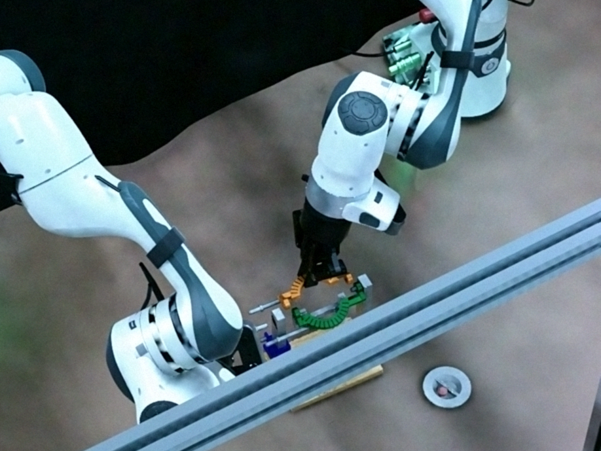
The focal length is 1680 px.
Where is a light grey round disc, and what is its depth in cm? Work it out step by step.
Position in the image: (451, 380)
Endpoints: (422, 387), (471, 387)
Span in pixels = 471 − 422 = 49 px
Physical span ≈ 7.5 cm
Depth = focal length × physical span ÷ span in pixels = 1680 × 7.5 ÷ 49 = 257.1 cm
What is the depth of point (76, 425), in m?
2.620
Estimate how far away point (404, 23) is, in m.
3.094
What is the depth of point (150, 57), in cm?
280.0
